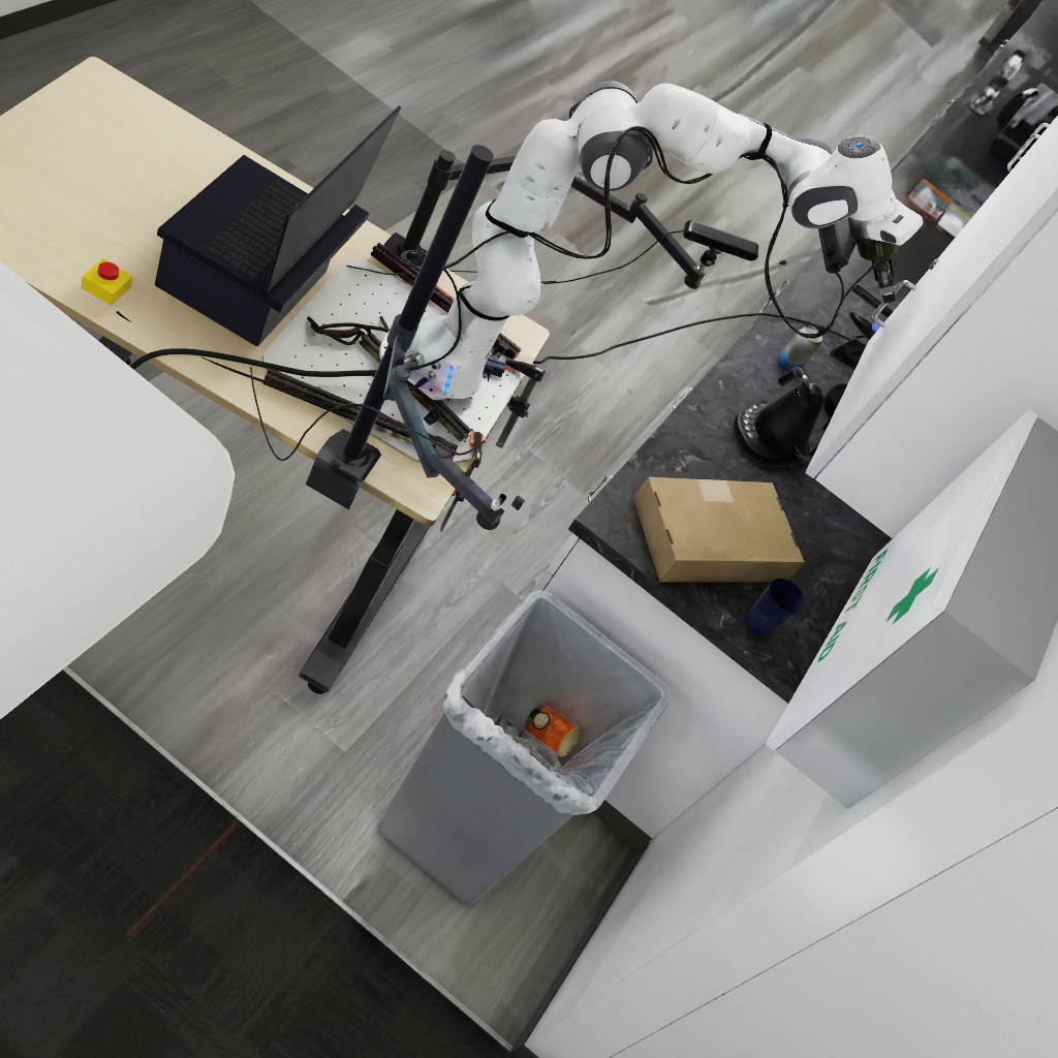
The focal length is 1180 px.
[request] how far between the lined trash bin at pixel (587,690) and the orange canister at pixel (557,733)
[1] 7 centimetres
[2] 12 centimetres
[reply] 2
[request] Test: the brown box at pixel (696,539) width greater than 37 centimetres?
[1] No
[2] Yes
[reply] 1
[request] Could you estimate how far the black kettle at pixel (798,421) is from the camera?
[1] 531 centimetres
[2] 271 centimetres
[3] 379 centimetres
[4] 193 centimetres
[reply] 2
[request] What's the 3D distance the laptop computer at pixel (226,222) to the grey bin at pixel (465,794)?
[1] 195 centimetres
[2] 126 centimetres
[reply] 2
